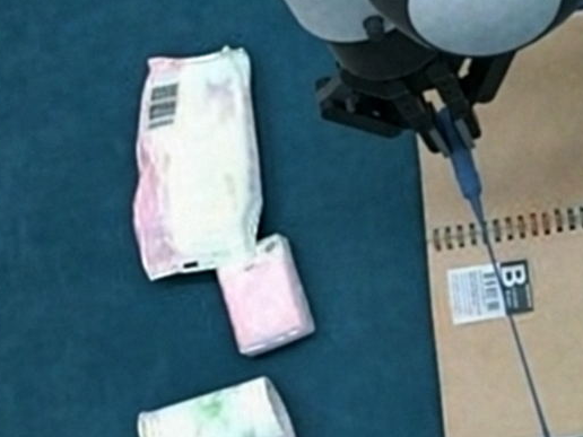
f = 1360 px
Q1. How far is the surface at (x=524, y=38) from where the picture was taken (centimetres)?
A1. 59.2

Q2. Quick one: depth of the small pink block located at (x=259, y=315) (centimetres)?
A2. 97.6

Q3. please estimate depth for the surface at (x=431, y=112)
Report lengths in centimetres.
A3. 86.3

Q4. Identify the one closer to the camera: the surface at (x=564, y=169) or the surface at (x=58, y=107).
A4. surface at (x=564, y=169)

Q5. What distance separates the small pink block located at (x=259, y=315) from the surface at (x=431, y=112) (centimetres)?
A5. 20.9

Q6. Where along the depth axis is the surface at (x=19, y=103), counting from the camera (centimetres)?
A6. 111.3

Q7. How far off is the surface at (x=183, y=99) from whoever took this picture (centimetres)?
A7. 102.9

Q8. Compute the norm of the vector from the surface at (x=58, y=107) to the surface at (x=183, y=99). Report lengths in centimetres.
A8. 12.8

